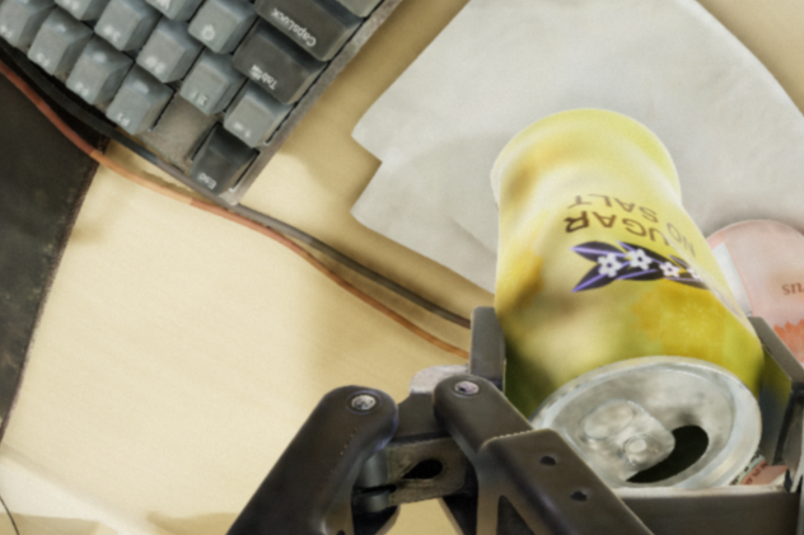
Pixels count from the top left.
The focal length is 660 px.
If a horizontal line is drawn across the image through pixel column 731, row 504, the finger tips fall above it.
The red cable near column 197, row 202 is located 0.185 m from the end effector's fingertips.
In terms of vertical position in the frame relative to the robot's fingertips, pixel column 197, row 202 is further up.
